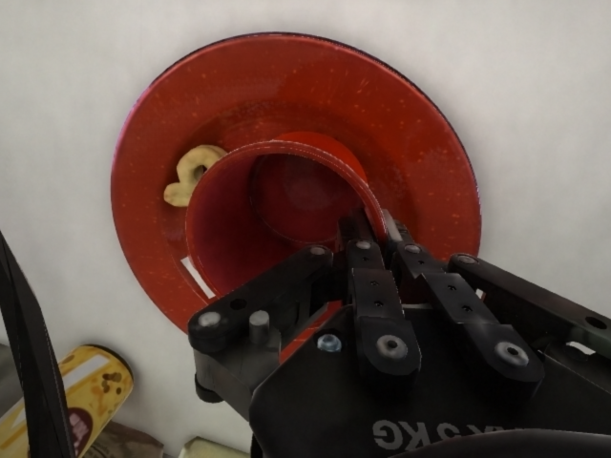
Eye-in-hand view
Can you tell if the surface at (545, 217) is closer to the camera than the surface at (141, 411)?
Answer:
Yes
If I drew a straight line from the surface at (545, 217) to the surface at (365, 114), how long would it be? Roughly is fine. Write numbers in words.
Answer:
Thirteen centimetres
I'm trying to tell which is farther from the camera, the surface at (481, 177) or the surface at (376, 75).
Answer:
The surface at (481, 177)
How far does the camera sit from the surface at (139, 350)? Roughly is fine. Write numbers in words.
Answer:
Thirty-four centimetres
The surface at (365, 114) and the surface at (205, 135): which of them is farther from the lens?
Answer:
The surface at (205, 135)
